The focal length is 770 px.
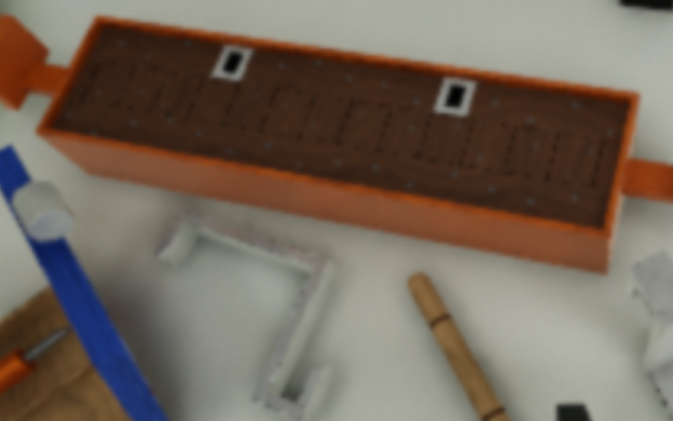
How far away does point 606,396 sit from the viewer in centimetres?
28.4

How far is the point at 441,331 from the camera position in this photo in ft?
1.002

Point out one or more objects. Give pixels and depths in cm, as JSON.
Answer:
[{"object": "trough", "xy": [441, 121], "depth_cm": 31.6}]

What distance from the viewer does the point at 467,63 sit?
369mm

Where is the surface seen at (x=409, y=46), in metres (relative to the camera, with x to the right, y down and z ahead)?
(0.038, -0.080, 0.382)

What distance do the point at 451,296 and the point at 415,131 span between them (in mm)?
71

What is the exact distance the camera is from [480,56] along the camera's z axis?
1.208 ft

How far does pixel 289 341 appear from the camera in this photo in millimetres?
319

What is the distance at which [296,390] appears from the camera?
0.325 meters

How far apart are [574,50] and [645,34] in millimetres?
34

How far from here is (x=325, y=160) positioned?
325mm

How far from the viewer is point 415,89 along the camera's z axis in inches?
12.86

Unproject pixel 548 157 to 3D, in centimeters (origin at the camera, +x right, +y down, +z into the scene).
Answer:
(8.4, -2.1, 29.5)
